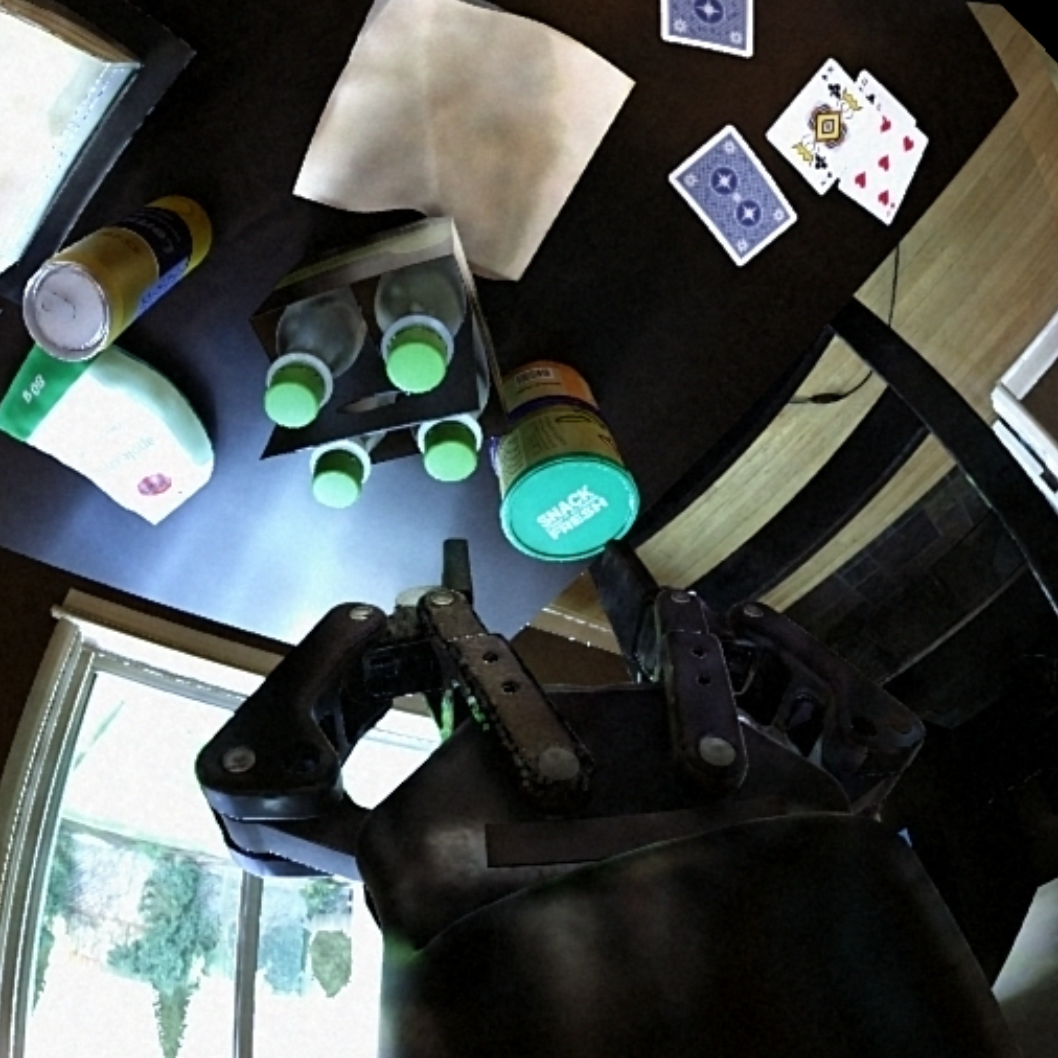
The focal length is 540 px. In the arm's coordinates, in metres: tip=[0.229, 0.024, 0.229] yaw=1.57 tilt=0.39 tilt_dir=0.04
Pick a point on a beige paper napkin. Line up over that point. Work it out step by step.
Beige paper napkin: pixel (431, 53)
Going straight down, the gripper lands at: (480, 290)
Offset right in the image ≈ -0.034 m
Offset up in the image ≈ 0.163 m
Image right, in the arm's axes = (cos(yaw), sin(yaw)) = (cos(1.57), sin(1.57)) = (0.001, 1.000)
Image up, in the arm's axes = (-sin(yaw), cos(yaw)) = (-1.000, 0.001)
Move = offset right × image right + offset up × image up = -0.034 × (0.001, 1.000) + 0.163 × (-1.000, 0.001) = (-0.163, -0.034) m
Target = tip + move = (0.229, 0.024) + (-0.163, -0.034) = (0.066, -0.010) m
Length of the move = √((-0.163)² + (-0.034)²) = 0.167 m
Lined up before moving (within 0.02 m)? 0.167 ≥ 0.02, so no
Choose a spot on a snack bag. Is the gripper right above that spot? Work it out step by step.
Snack bag: pixel (116, 404)
Going straight down, the gripper lands at: (480, 290)
Offset right in the image ≈ -0.283 m
Offset up in the image ≈ -0.059 m
Image right, in the arm's axes = (cos(yaw), sin(yaw)) = (cos(1.57), sin(1.57)) = (0.001, 1.000)
Image up, in the arm's axes = (-sin(yaw), cos(yaw)) = (-1.000, 0.001)
Move = offset right × image right + offset up × image up = -0.283 × (0.001, 1.000) + (-0.059) × (-1.000, 0.001) = (0.059, -0.283) m
Target = tip + move = (0.229, 0.024) + (0.059, -0.283) = (0.288, -0.259) m
Length of the move = √(0.059² + (-0.283)²) = 0.289 m
Lined up (within 0.02 m)? 0.289 ≥ 0.02, so no
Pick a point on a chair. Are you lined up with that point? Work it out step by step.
Chair: pixel (902, 415)
Going straight down, the gripper lands at: (480, 290)
Offset right in the image ≈ 0.321 m
Offset up in the image ≈ -0.015 m
Image right, in the arm's axes = (cos(yaw), sin(yaw)) = (cos(1.57), sin(1.57)) = (0.001, 1.000)
Image up, in the arm's axes = (-sin(yaw), cos(yaw)) = (-1.000, 0.001)
Move = offset right × image right + offset up × image up = 0.321 × (0.001, 1.000) + (-0.015) × (-1.000, 0.001) = (0.015, 0.321) m
Target = tip + move = (0.229, 0.024) + (0.015, 0.321) = (0.244, 0.345) m
Length of the move = √(0.015² + 0.321²) = 0.321 m
Lined up (within 0.02 m)? 0.321 ≥ 0.02, so no
